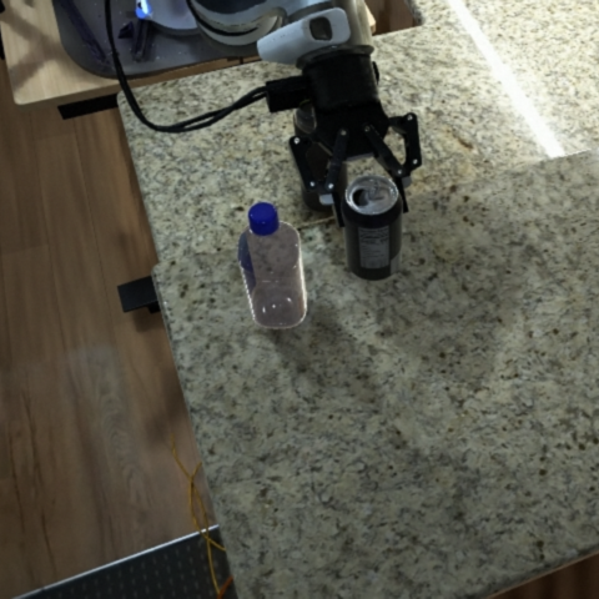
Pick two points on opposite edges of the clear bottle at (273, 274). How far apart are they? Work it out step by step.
Real span ≈ 6.5 cm
Opposite edges: (243, 278), (303, 271)
Span in the image = √((303 − 243)² + (278 − 271)²) = 60 px
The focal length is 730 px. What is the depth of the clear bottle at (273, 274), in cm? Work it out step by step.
Depth = focal length × real span / span in the image = 730 × 6.5 / 60 = 79.1 cm
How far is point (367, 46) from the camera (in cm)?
76.2
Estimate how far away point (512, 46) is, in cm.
133.8
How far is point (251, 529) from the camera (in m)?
0.73
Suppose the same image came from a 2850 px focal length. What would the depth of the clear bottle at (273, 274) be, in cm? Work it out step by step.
Depth = focal length × real span / span in the image = 2850 × 6.5 / 60 = 308.8 cm
